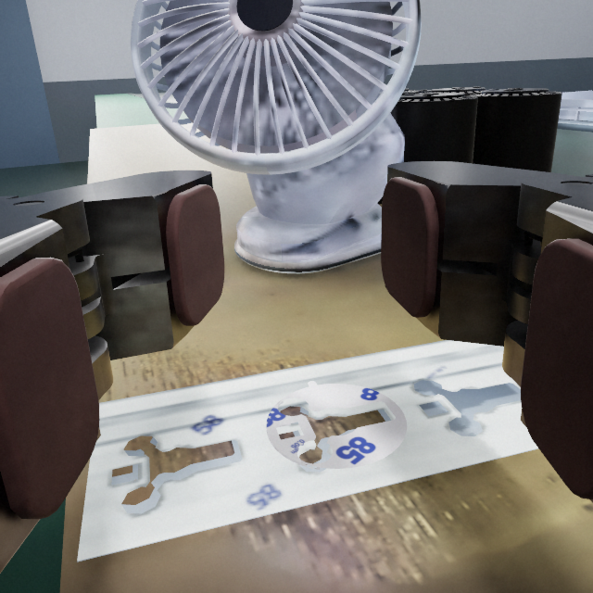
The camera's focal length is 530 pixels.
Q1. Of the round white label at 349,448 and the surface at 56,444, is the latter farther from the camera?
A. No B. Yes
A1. A. No

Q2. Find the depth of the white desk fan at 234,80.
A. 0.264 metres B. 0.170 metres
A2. A. 0.264 metres

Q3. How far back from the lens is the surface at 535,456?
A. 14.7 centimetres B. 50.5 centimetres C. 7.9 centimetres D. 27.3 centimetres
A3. A. 14.7 centimetres

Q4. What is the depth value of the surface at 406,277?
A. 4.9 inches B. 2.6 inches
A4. A. 4.9 inches

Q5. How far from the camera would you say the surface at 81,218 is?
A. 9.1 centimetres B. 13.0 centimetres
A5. A. 9.1 centimetres

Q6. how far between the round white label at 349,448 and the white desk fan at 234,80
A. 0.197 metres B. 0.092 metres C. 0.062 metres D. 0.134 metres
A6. A. 0.197 metres

